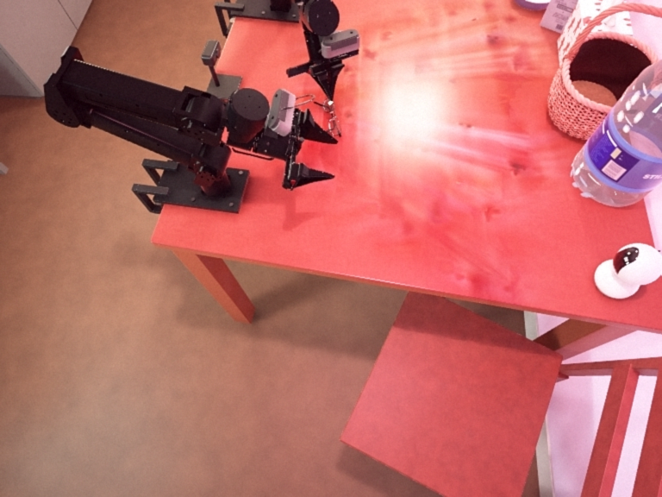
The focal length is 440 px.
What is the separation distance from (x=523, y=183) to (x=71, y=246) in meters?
1.713

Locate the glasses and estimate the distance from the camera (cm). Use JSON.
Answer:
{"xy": [336, 127], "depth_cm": 104.7}

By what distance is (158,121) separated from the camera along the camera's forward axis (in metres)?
0.759

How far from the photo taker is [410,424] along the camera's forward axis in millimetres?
1057

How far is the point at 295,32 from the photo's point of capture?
3.950ft

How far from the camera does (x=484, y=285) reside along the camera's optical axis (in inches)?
34.73

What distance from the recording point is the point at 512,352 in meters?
1.118

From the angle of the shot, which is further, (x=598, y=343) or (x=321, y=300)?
(x=321, y=300)

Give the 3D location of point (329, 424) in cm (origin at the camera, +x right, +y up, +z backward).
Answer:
(-0.4, -59.6, -147.6)

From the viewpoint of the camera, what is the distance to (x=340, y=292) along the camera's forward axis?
1.671 meters

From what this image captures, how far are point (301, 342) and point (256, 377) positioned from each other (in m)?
0.199

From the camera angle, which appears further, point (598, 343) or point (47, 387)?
point (47, 387)

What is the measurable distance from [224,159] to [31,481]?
4.413ft

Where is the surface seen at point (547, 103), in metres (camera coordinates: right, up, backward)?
(0.516, 0.346, -1.040)

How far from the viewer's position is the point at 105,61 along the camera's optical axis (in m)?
2.229

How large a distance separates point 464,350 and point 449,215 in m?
0.387

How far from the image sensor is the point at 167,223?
3.179 ft

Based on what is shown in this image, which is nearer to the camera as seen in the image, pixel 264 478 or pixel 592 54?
pixel 592 54
